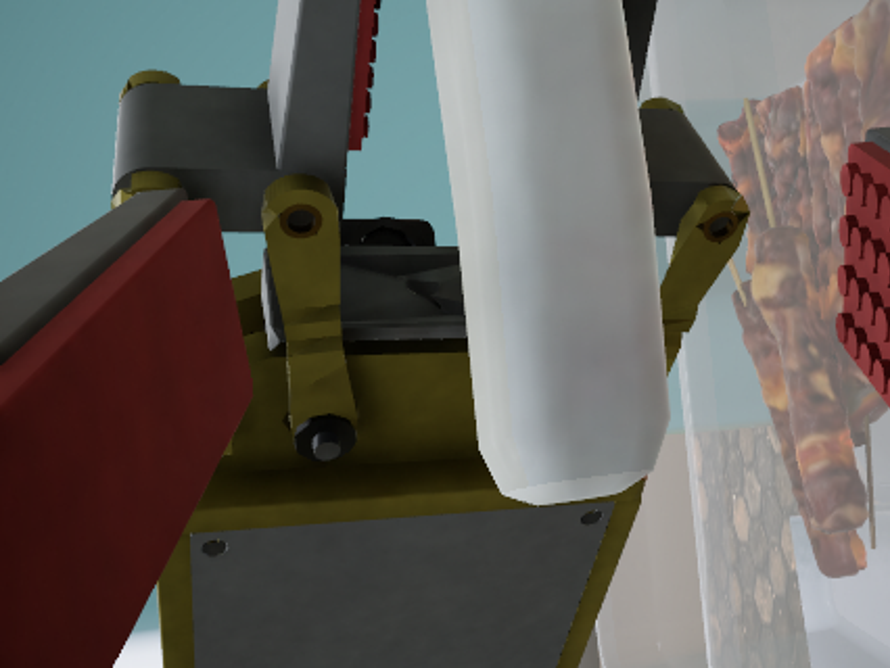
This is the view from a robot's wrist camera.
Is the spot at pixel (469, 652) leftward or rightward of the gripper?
Left.
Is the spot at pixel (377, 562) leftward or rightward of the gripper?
Left.
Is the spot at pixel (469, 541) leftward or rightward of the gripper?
Left.
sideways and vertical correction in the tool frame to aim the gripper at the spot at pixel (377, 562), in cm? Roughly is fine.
3 centimeters left and 8 centimeters down.
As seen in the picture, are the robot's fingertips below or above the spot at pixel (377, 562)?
Above.
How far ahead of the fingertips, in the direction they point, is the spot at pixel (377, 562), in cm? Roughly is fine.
About 6 centimeters.
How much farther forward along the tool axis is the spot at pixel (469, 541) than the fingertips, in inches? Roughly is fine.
About 3 inches.
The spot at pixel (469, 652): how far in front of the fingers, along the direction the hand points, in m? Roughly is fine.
About 0.08 meters.
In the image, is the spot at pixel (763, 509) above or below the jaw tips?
Below.
